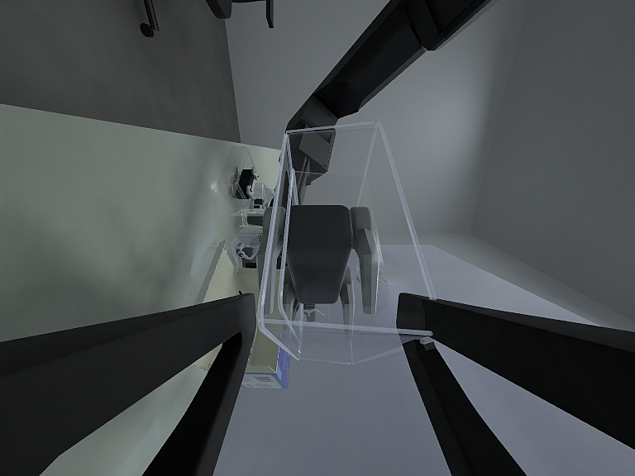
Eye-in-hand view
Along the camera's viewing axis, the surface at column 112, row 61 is 100.6 centimetres out.
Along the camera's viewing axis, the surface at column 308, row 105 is 49.7 centimetres out.
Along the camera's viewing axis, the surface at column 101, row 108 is 95.9 centimetres out.
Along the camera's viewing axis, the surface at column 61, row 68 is 81.7 centimetres out.
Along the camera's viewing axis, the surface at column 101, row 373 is 2.4 centimetres out.
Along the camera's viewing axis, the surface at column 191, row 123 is 158.7 centimetres out.
